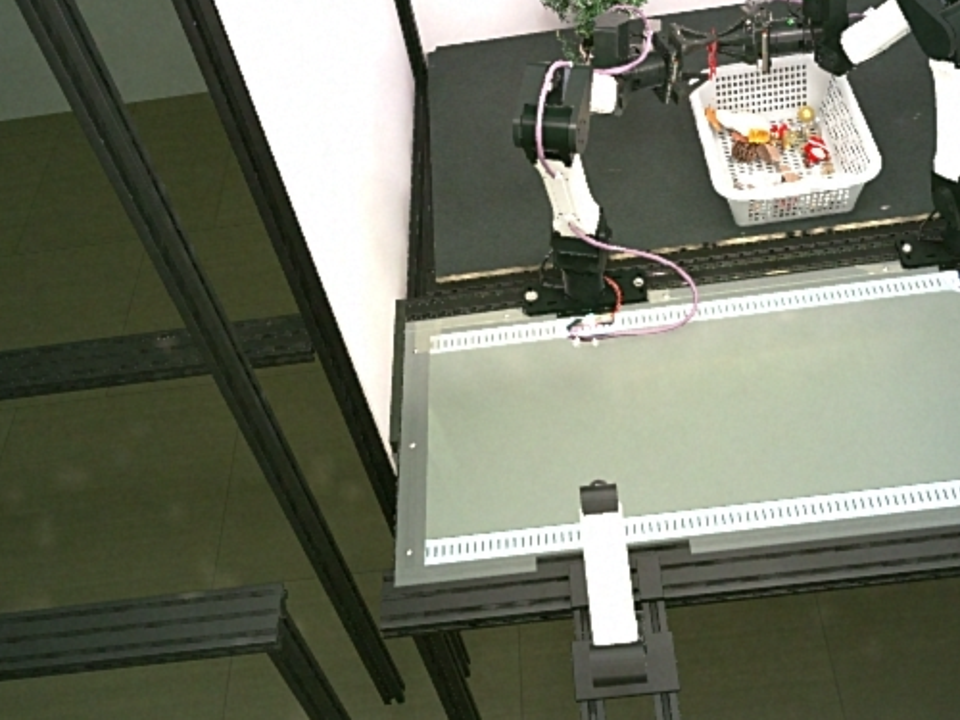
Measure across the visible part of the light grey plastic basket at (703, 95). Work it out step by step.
Actual size ≈ 27.6 cm
Edges: (706, 159), (863, 117)
Size in the image = √((863 - 706)² + (159 - 117)²) = 163 px
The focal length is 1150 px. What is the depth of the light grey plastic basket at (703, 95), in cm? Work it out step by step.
Distance from the camera = focal length · actual size / size in the image = 1150 · 27.6 / 163 = 194.7 cm
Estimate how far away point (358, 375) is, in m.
1.600
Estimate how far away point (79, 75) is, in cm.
117.9
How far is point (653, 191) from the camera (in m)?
2.034
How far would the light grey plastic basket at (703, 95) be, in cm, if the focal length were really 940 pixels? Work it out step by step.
Distance from the camera = focal length · actual size / size in the image = 940 · 27.6 / 163 = 159.2 cm
